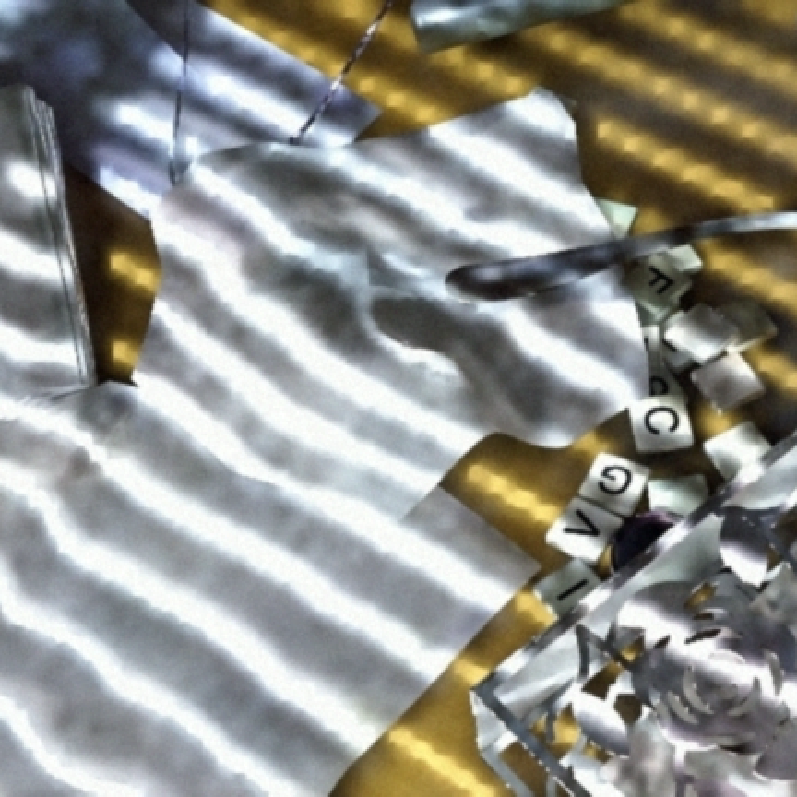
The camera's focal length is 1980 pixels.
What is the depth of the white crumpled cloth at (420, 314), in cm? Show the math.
True span ≈ 17.1 cm
Opposite edges: (135, 366), (621, 279)
Span in the image = √((621 − 135)² + (366 − 279)²) = 494 px
Depth = focal length × true span ÷ span in the image = 1980 × 17.1 ÷ 494 = 68.5 cm
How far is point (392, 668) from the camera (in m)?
0.604
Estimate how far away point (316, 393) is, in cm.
64.8
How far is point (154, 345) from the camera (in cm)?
68.7
